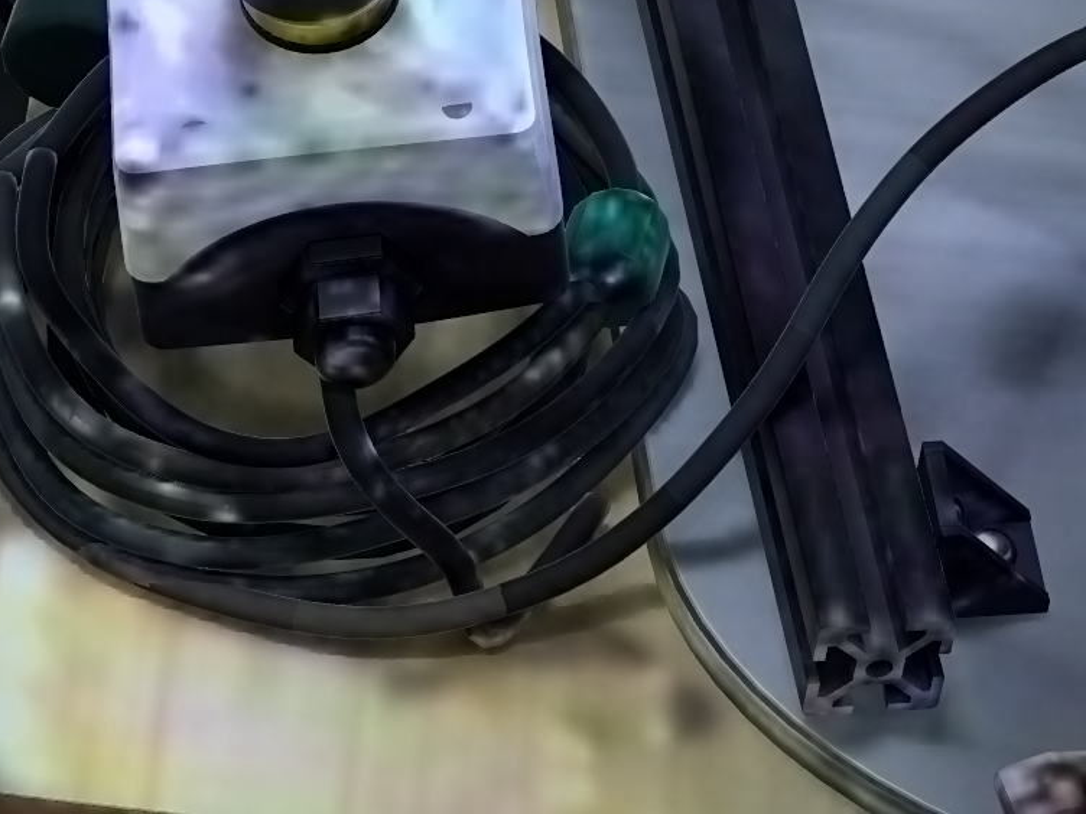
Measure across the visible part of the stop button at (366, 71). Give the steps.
Physical span ≈ 7.8 cm
Edge pixels: (111, 104), (541, 50)
Span in pixels = √((541 − 111)² + (104 − 50)²) = 433 px
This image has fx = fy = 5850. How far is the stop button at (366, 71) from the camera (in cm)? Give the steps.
Depth = focal length × physical span ÷ span in pixels = 5850 × 7.8 ÷ 433 = 105.4 cm
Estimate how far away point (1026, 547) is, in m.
1.086
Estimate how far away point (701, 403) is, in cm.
110.9
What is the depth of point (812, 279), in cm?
110.7
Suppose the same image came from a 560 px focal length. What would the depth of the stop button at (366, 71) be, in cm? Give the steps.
Depth = focal length × physical span ÷ span in pixels = 560 × 7.8 ÷ 433 = 10.1 cm
